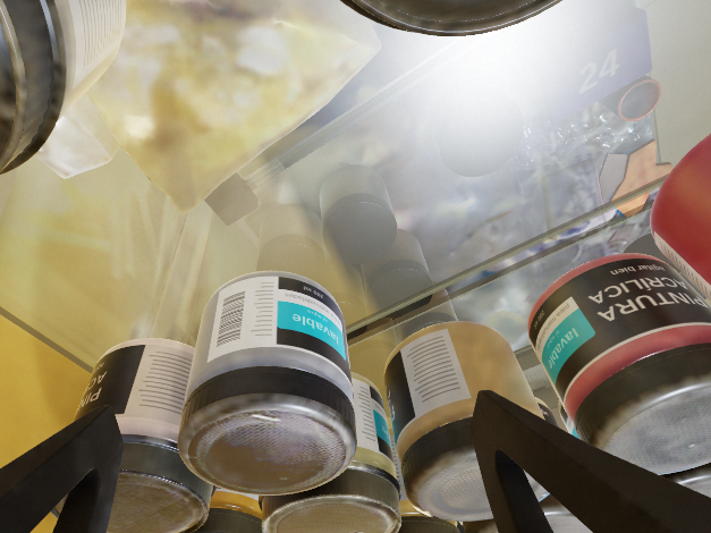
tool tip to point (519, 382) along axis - 70 millimeters
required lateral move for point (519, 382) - Right
